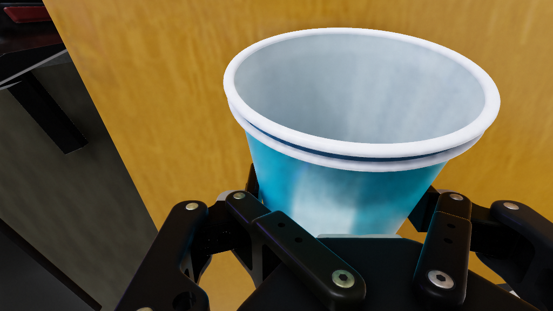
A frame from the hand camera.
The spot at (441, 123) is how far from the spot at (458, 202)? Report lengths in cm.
3.4 cm

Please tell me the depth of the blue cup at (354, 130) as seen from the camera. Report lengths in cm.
17.0 cm

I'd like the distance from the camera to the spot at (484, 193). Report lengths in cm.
23.6 cm

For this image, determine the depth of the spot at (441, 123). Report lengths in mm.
120 mm

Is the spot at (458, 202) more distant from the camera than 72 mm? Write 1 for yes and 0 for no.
1

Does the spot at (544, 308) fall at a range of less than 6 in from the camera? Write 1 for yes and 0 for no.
1

